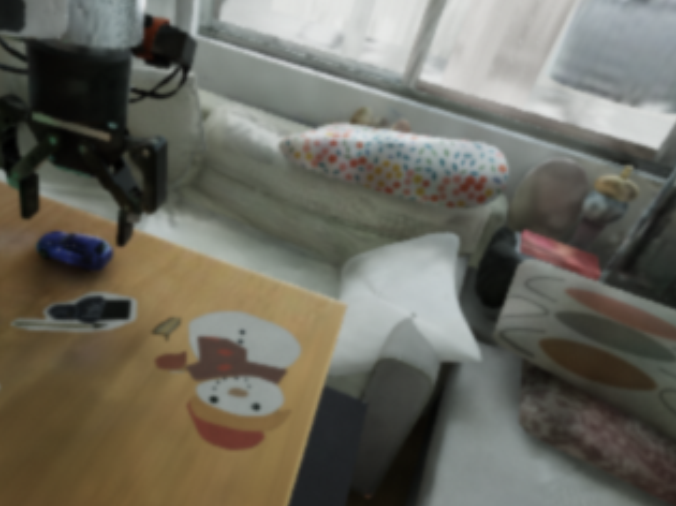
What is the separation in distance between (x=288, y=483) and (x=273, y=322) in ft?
0.504

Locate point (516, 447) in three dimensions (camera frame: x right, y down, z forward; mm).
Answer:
(360, 411, 1139)

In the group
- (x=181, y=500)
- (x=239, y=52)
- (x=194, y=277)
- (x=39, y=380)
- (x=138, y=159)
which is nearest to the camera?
(x=181, y=500)

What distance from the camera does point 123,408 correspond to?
327 millimetres

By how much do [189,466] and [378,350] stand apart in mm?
928

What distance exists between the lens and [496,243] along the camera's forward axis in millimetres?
1595

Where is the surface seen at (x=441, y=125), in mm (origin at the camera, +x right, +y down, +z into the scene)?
(338, -446, 1871)

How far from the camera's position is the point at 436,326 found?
1.252m

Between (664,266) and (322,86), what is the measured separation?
4.269 ft

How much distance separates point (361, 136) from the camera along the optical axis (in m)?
1.649

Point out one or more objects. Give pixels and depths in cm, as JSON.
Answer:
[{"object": "red box", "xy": [559, 258], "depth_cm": 168.9}, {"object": "mottled reddish cushion", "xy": [649, 464], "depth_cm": 111.2}, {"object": "patterned cushion", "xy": [659, 387], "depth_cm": 117.9}, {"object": "white pillow", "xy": [374, 284], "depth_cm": 140.8}, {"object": "patterned pillow", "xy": [359, 164], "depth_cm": 159.8}]

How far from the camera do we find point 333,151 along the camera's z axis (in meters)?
1.606

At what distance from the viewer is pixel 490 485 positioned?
1.034m

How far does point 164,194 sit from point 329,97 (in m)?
1.628

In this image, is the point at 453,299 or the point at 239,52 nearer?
the point at 453,299

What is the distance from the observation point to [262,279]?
494 millimetres

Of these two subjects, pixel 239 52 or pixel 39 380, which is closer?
pixel 39 380

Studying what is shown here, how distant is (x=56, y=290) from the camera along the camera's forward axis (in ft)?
1.304
